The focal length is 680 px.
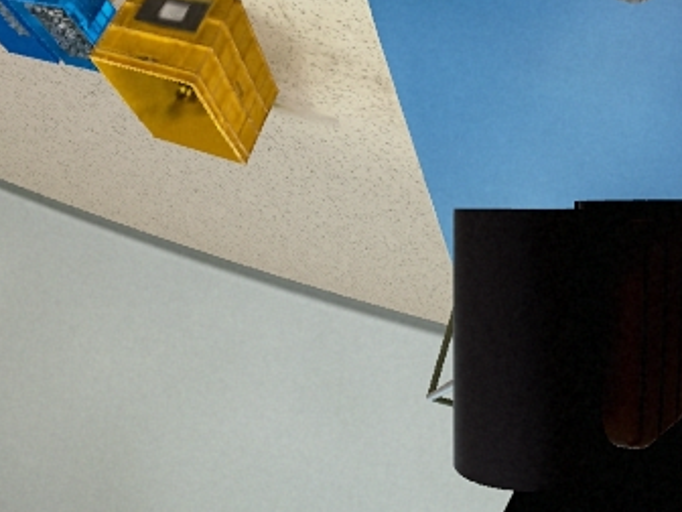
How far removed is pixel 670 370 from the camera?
0.158 ft

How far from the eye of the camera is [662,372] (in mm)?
47

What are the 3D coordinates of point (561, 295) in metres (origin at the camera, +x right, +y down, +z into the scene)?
(0.014, 0.003, 0.042)

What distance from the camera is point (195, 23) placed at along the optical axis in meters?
1.75

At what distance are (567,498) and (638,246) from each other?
0.071ft

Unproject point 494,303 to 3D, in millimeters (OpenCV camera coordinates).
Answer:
(10, 3, 44)

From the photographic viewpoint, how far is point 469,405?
4.6 centimetres

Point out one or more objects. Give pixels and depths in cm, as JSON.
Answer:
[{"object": "yellow crate", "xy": [218, 66], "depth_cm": 180.8}]

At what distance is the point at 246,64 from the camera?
6.445ft

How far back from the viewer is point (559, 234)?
4.2 cm

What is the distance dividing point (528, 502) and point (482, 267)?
2.0 cm

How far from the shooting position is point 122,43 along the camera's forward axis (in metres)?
1.79

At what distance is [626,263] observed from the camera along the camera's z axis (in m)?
0.04
